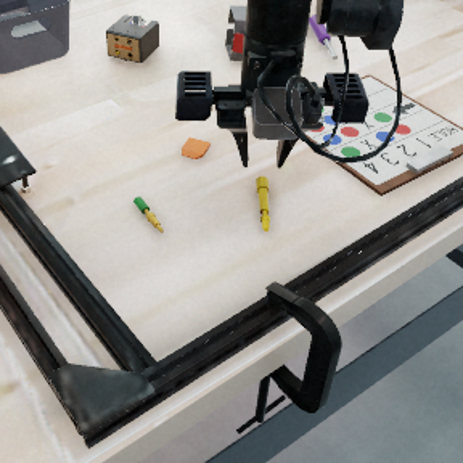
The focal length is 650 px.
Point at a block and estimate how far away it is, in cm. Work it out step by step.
Pixel: (147, 45)
Endpoints: (106, 37), (158, 37)
Apparent size = 158 − 106 = 52 px
Actual size ≈ 7.6 cm
Depth = focal length × actual size / apparent size = 650 × 7.6 / 52 = 95.0 cm
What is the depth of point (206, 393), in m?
0.511
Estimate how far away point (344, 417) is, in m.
1.388
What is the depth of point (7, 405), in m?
0.504
